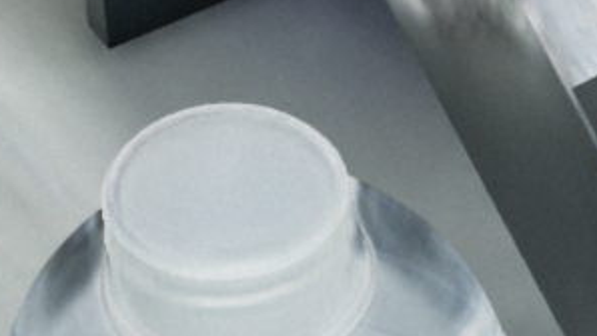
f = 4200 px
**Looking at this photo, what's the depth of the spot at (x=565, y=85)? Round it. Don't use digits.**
Seventy-six centimetres.

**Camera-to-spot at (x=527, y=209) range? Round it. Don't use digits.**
Seventy-nine centimetres.

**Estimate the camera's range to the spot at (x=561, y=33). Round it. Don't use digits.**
Seventy-six centimetres.

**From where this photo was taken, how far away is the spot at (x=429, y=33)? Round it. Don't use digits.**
Eighty centimetres.

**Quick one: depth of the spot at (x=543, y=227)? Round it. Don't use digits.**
Seventy-nine centimetres.

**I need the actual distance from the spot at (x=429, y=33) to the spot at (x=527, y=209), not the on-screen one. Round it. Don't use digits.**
Four centimetres.

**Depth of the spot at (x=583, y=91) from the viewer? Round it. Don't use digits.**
Seventy-five centimetres.

